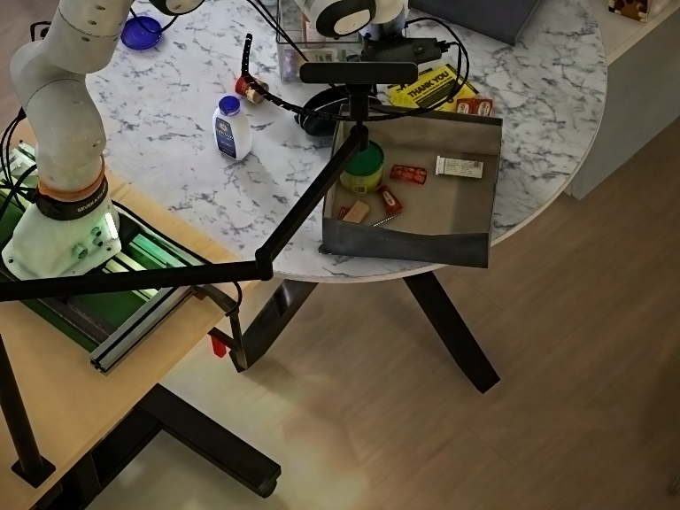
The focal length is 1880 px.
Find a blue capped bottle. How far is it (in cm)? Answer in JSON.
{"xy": [231, 135], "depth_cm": 357.5}
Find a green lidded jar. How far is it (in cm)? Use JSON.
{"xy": [356, 187], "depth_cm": 356.1}
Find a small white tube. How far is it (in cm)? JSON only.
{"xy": [471, 166], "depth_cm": 357.4}
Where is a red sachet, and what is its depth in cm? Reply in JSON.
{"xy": [391, 200], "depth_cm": 355.6}
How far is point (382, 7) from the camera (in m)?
3.285
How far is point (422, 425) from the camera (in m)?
4.118
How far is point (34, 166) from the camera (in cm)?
330.2
